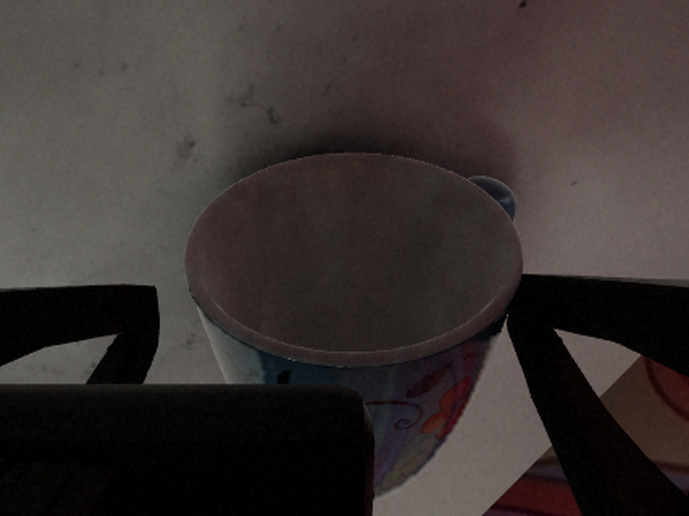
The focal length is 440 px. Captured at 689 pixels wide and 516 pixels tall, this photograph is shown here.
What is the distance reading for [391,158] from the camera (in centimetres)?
13.4

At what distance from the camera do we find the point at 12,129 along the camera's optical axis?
118 mm

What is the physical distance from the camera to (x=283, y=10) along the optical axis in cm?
12.3

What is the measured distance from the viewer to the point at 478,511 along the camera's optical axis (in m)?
0.291

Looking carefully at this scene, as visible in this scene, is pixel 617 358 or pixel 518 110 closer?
pixel 518 110

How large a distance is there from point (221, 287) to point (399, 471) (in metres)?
0.068

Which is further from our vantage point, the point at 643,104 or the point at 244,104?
the point at 643,104

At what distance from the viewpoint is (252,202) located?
129 millimetres

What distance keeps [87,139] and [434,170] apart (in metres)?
0.100

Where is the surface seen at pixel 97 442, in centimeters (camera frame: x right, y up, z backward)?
(-1.3, -1.0, -2.4)

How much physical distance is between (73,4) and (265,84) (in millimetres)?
51

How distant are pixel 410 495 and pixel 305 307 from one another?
0.532 ft

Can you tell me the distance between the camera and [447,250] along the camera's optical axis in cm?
13.7

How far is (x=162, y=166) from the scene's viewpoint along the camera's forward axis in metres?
0.133

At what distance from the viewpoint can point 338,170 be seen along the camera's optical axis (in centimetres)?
13.8

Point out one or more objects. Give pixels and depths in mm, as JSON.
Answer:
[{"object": "blue mug", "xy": [404, 271], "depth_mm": 156}]

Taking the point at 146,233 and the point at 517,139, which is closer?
the point at 146,233

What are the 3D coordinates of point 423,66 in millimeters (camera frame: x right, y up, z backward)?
(25, 62, -141)
